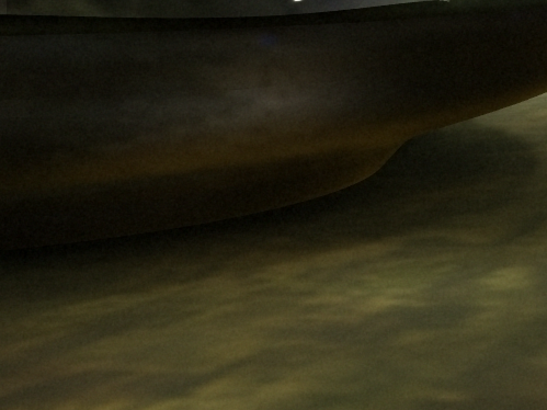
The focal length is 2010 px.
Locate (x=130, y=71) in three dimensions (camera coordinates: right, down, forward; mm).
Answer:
(-17, -16, 244)

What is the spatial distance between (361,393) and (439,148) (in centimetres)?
17.8

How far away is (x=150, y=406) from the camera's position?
0.205 metres

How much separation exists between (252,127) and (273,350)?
0.044 metres

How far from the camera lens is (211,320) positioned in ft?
0.796

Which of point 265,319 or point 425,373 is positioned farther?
point 265,319

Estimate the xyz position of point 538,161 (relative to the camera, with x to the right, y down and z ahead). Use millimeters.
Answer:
(47, -8, 358)

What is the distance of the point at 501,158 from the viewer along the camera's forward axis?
364 millimetres

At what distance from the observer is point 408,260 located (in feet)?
0.899

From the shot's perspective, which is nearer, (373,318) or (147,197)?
(373,318)

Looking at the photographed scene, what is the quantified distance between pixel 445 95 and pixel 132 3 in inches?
2.38

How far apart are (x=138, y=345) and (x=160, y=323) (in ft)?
0.036

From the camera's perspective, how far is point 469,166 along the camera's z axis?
35.6cm

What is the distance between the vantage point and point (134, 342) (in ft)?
0.765

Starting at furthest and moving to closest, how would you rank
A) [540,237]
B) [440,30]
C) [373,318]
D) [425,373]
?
[540,237], [440,30], [373,318], [425,373]

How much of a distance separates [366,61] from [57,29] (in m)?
0.045

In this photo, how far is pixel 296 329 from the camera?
0.236 meters

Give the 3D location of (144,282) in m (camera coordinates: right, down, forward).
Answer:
(-0.017, 0.010, 0.267)

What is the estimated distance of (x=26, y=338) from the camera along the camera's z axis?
0.238 m

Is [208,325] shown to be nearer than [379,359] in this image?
No

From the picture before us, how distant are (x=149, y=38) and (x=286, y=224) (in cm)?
7.2

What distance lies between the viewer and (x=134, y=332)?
23.8cm

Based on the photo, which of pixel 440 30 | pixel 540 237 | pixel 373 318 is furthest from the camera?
pixel 540 237
